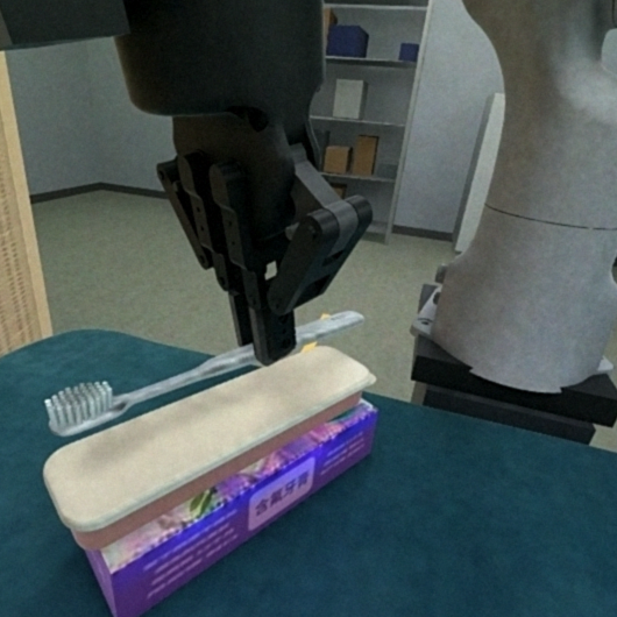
The z-distance from the camera to pixel column 242, row 168 is 15.9 cm.
The distance separating pixel column 565, row 0 and the white toothbrush at column 69, row 406 is roughly 39.5 cm.
Subtracting the depth of the white toothbrush at column 69, row 406 from that of pixel column 430, row 359 gives 23.9 cm.
Seen from the camera, pixel column 460, row 373 lies at a depth of 39.8 cm.
The estimated depth of pixel column 11, row 360 from the camera is 36.8 cm.
The direct distance between pixel column 552, row 605 and pixel column 460, row 373 works out to 19.4 cm.
